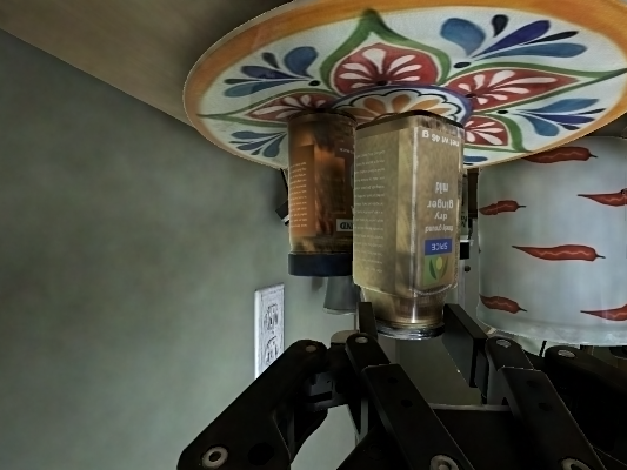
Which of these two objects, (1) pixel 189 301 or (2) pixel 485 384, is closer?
(2) pixel 485 384

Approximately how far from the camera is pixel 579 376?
0.315 feet

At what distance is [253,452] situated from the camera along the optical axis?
72mm

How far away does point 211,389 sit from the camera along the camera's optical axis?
0.930 feet

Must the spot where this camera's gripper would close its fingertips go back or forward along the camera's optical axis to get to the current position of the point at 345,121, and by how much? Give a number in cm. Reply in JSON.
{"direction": "forward", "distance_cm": 4.3}

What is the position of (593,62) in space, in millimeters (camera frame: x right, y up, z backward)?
(120, 74, -128)

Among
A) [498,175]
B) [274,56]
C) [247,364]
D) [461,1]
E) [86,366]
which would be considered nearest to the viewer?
[461,1]

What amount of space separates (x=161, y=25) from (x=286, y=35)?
0.06 m

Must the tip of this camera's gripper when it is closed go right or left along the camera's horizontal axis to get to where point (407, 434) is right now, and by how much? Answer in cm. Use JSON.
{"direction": "left", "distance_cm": 2.7}

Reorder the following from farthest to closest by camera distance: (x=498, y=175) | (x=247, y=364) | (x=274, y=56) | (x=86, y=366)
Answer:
(x=247, y=364), (x=498, y=175), (x=86, y=366), (x=274, y=56)

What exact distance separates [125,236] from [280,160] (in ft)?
0.46

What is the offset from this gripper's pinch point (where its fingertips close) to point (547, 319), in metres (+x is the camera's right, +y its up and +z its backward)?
(0.155, -0.029, -0.102)

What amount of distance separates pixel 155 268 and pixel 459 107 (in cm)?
23.1

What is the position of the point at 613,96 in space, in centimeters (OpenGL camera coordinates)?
(15.6, 7.2, -15.6)

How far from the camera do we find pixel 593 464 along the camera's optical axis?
59 millimetres

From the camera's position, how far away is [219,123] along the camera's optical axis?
0.21m

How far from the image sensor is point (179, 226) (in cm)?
25.1

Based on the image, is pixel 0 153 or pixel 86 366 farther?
pixel 86 366

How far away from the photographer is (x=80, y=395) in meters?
0.18

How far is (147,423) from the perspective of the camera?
221 millimetres

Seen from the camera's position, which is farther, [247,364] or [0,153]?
[247,364]

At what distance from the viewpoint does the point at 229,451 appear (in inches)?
2.80

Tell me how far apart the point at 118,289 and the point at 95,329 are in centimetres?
2.5

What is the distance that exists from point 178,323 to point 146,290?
1.62 inches

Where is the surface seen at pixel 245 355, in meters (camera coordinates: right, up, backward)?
(-0.070, -0.125, -0.336)

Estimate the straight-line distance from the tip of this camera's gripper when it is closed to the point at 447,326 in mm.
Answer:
20

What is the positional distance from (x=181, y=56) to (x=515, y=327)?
12.86 inches
